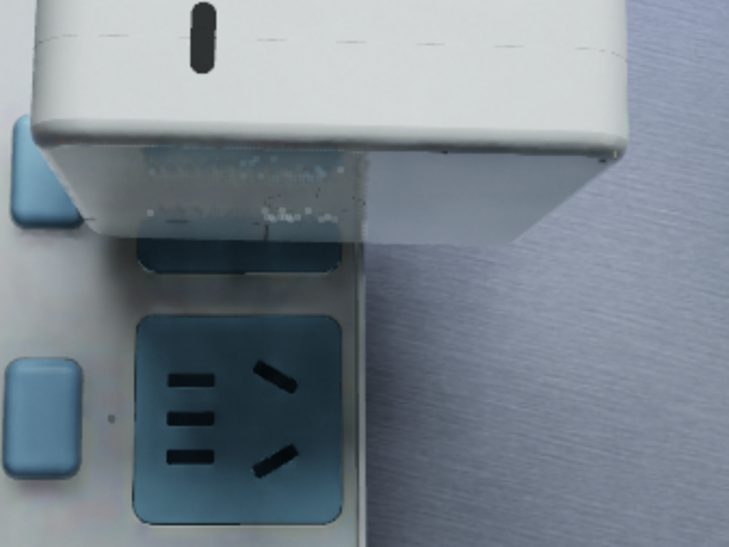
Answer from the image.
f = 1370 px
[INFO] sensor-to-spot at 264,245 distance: 23.4 cm.
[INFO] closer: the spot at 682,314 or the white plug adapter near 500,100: The white plug adapter near 500,100.
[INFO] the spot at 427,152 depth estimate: 16.4 cm.
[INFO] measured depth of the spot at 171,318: 23.1 cm.
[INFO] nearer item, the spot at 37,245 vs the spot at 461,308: The spot at 37,245.
